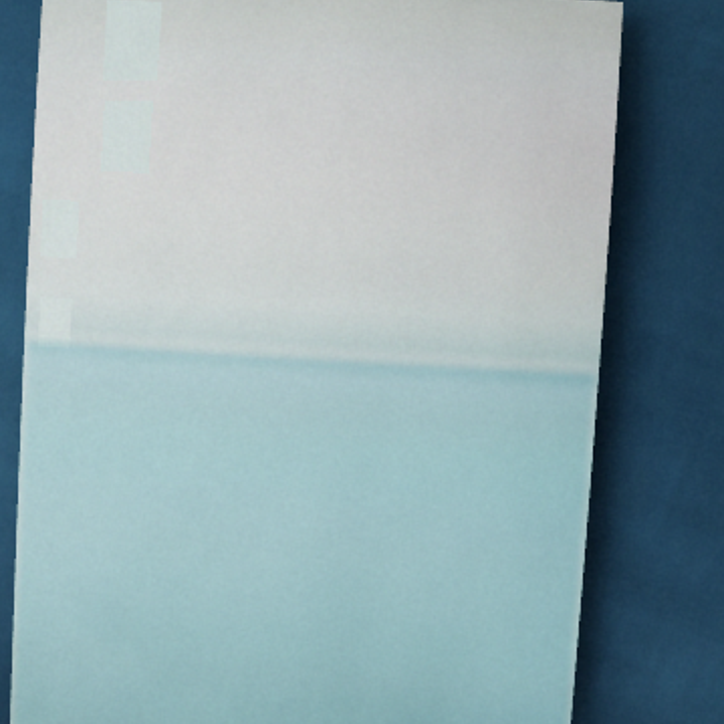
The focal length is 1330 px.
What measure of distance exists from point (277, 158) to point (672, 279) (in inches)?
1.95

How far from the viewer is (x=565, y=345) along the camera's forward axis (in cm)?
15.4

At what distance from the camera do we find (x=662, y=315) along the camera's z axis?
16.2cm

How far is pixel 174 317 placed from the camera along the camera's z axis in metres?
0.157

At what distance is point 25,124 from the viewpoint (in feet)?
0.523

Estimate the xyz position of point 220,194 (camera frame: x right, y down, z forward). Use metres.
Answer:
(-0.016, -0.019, 0.155)

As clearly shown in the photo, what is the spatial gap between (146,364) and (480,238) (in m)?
0.042

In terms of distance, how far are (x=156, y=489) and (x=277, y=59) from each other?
2.05 inches

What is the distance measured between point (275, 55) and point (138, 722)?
0.081 metres

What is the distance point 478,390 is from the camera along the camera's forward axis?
0.505 ft

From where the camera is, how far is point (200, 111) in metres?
0.156

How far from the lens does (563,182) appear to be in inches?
6.00

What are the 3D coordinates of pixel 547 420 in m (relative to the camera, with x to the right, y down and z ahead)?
(0.021, 0.007, 0.155)

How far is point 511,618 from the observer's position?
15.7 cm
